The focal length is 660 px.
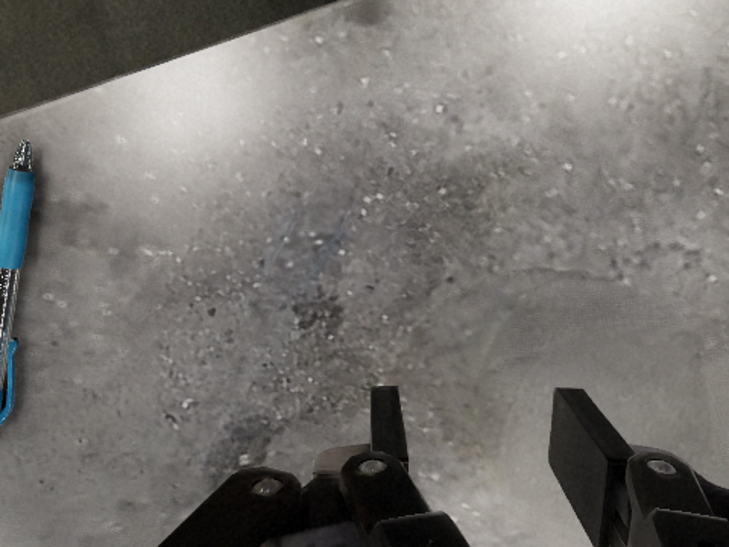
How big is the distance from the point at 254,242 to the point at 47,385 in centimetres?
11.9

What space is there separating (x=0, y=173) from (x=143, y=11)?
1051 mm

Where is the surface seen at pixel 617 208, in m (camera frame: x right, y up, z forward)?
(0.103, 0.026, 0.265)

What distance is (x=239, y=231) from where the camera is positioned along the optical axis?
0.282m

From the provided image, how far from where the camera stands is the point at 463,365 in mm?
287

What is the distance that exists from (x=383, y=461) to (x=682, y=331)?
0.202m

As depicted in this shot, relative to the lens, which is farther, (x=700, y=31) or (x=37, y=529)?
(x=37, y=529)

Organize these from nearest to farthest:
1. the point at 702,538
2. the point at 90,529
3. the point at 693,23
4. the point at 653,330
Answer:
1. the point at 702,538
2. the point at 693,23
3. the point at 653,330
4. the point at 90,529

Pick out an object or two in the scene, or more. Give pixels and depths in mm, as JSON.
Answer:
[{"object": "blue pen", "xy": [15, 192], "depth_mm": 274}]

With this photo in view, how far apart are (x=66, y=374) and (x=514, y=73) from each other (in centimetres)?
23.5

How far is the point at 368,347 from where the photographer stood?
0.289m

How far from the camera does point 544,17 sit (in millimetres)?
251

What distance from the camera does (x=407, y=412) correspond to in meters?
0.294

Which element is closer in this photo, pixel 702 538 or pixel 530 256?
pixel 702 538

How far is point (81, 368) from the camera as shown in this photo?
0.994 feet

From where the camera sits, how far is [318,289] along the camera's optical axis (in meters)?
0.284

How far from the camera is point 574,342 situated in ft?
0.918

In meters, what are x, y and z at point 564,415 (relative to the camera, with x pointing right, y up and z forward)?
(0.048, -0.034, 0.156)
